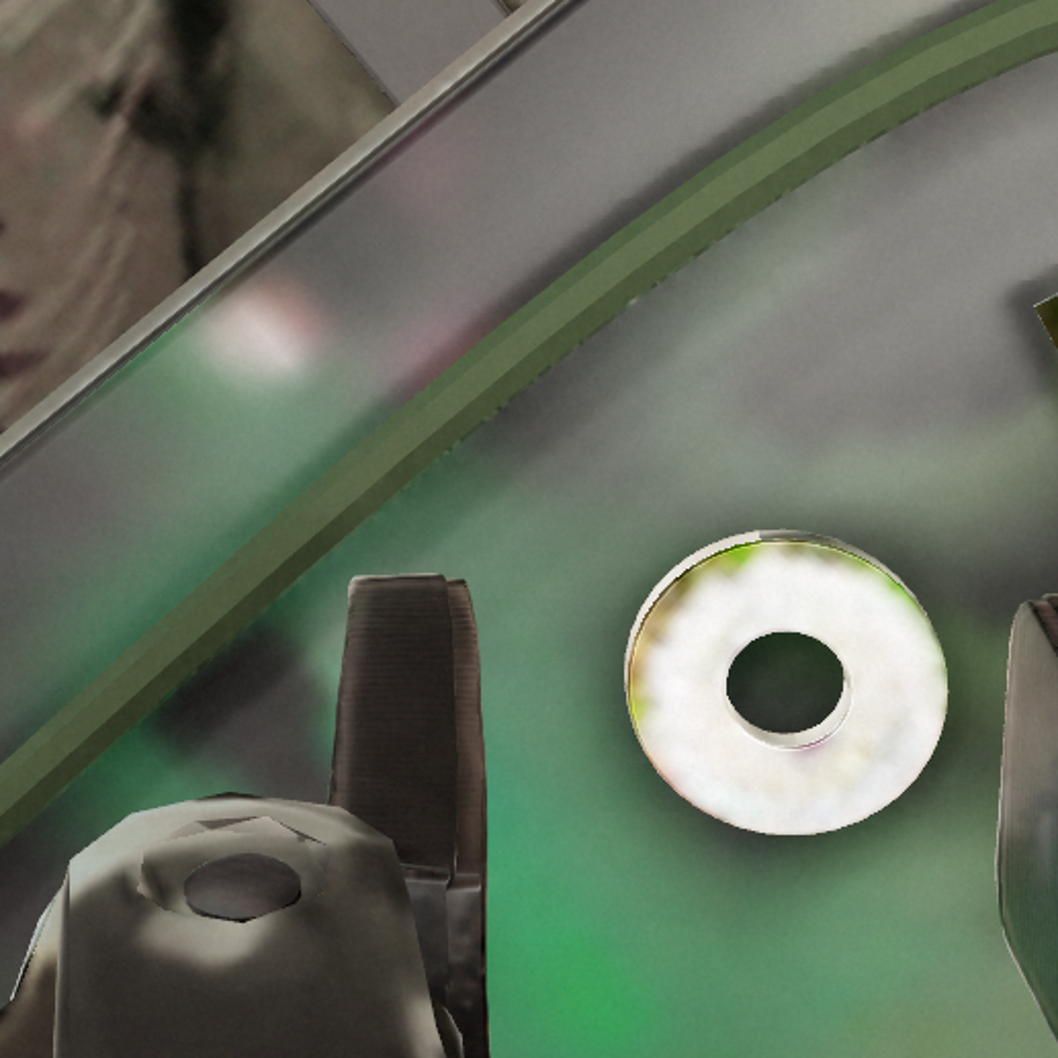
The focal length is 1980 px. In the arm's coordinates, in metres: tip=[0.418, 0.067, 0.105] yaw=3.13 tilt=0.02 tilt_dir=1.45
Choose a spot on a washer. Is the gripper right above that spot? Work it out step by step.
Washer: at (907, 711)
Spot straight below the gripper: (711, 653)
Offset right in the picture ≈ 0.013 m
Offset up in the picture ≈ -0.004 m
Picture right, in the arm's axes = (cos(yaw), sin(yaw)) = (cos(3.13), sin(3.13)) = (-1.000, 0.012)
Picture up, in the arm's axes = (-sin(yaw), cos(yaw)) = (-0.012, -1.000)
Move = offset right × picture right + offset up × picture up = 0.013 × (-1.000, 0.012) + (-0.004) × (-0.012, -1.000) = (-0.013, 0.004) m
Goal = tip + move = (0.418, 0.067) + (-0.013, 0.004) = (0.405, 0.071) m
Length of the move = √((-0.013)² + 0.004²) = 0.014 m
Lined up (within 0.02 m)? 0.014 < 0.02, so yes
